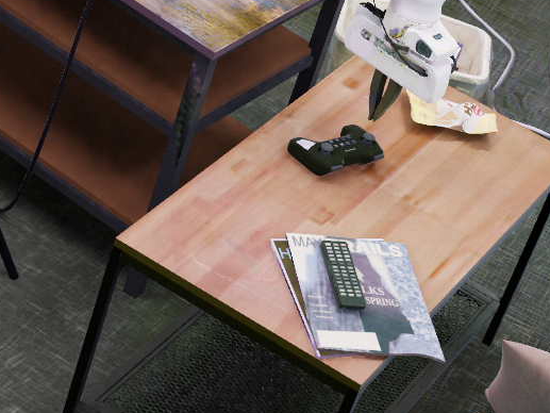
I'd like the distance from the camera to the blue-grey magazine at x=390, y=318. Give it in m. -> 3.13 m
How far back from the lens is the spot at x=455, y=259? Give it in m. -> 3.32 m
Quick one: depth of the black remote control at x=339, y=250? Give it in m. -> 3.20 m
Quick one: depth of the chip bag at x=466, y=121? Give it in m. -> 3.61 m
